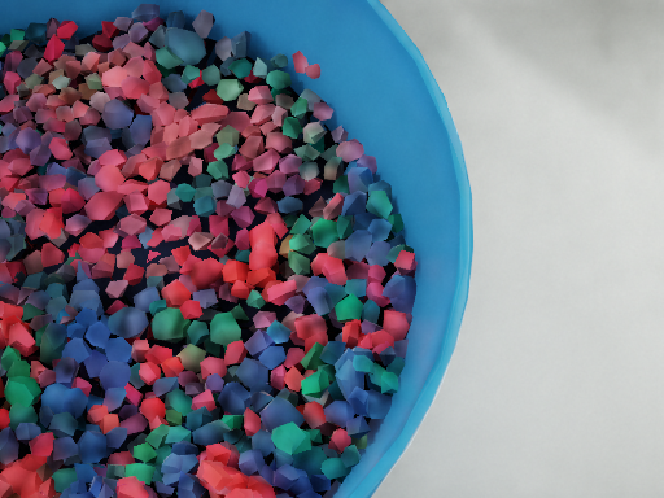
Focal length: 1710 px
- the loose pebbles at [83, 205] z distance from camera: 14.6 inches
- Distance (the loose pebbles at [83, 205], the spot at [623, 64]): 5.6 inches
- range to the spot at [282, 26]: 14.9 inches
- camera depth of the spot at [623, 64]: 16.8 inches
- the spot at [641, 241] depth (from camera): 15.8 inches
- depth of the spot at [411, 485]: 14.8 inches
